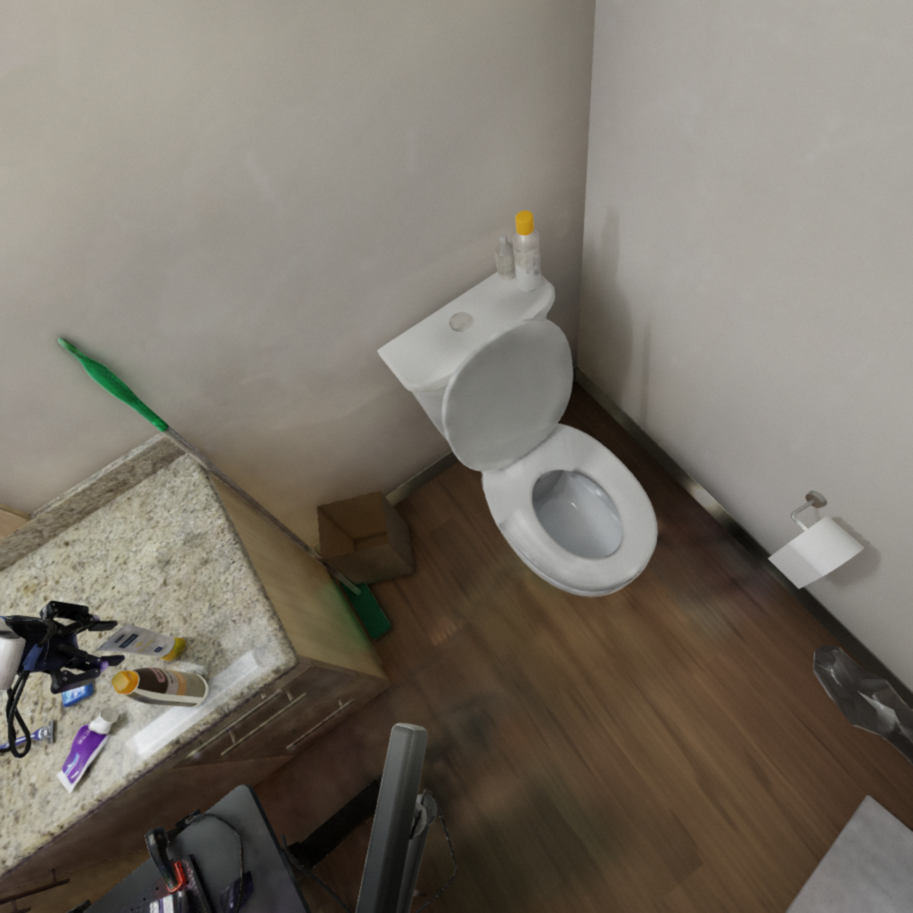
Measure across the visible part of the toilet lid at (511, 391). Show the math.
Physical span ≈ 37.6 cm
Opposite edges: (447, 440), (569, 348)
Span in pixels = √((569 − 447)² + (440 − 348)²) = 153 px
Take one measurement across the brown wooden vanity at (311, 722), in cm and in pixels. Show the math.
Physical span ≈ 35.5 cm
Opposite edges: (265, 757), (375, 675)
Span in pixels = √((375 − 265)² + (757 − 675)²) = 137 px
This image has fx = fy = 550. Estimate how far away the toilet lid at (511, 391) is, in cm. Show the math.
Depth = focal length × physical span / span in pixels = 550 × 37.6 / 153 = 135.2 cm
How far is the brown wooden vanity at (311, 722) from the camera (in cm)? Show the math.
Depth = focal length × physical span / span in pixels = 550 × 35.5 / 137 = 142.5 cm
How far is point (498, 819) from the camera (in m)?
1.56
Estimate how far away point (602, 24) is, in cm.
104.4
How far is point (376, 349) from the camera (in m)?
1.37
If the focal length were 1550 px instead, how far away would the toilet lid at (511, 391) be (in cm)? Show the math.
Depth = focal length × physical span / span in pixels = 1550 × 37.6 / 153 = 380.9 cm
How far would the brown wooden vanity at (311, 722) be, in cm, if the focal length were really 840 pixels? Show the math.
Depth = focal length × physical span / span in pixels = 840 × 35.5 / 137 = 217.7 cm
